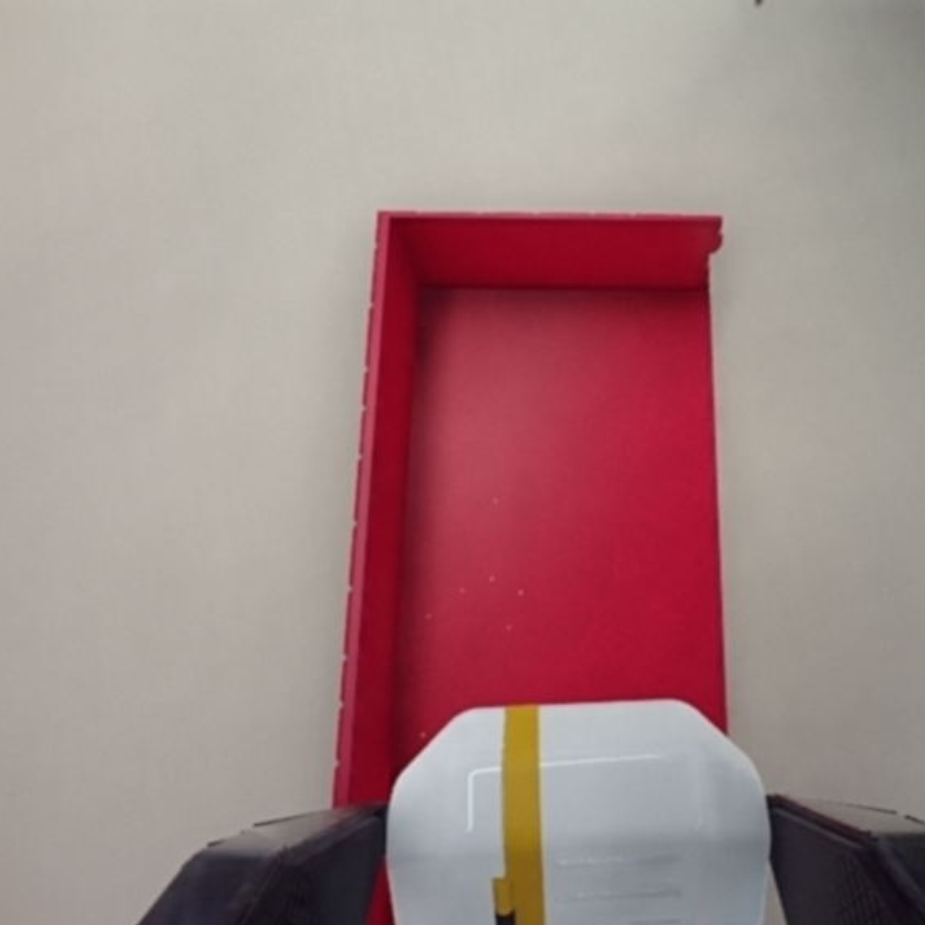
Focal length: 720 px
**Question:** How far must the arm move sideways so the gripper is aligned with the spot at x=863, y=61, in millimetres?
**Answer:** It's 80 millimetres to the right.

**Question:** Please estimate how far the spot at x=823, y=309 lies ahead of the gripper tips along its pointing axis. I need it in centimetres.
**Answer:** 10.1 centimetres.

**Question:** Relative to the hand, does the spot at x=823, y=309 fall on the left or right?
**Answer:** Pretty sure it's right.

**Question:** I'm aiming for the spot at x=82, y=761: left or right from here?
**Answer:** Left, that's it.

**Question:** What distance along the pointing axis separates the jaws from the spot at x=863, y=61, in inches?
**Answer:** 4.9 inches along the approach axis.

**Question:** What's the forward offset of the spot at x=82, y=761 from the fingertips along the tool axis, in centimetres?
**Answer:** Looks like 6.6 centimetres.

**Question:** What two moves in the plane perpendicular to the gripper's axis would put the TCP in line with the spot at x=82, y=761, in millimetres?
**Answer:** You'd move 106 millimetres to the left and 29 millimetres down.

